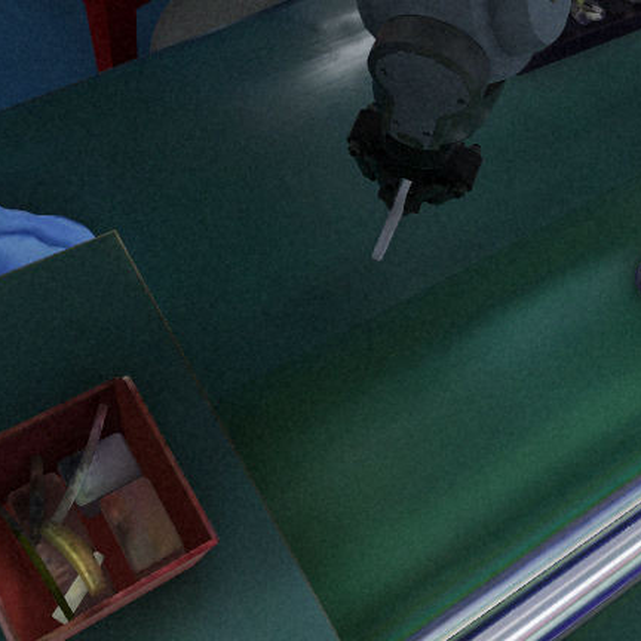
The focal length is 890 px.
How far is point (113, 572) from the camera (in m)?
0.521
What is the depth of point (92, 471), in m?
0.509
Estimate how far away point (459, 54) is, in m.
0.395
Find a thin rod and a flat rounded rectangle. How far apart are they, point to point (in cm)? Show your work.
Thin rod: at (57, 518), depth ~ 49.2 cm
Flat rounded rectangle: at (137, 517), depth ~ 49.3 cm
Difference in the image plane ~ 4.4 cm
Depth difference = 49.3 - 49.2 = 0.1 cm
Distance = sqrt(difference in the image plane**2 + depth difference**2) = sqrt(4.4**2 + 0.1**2) = 4.4 cm
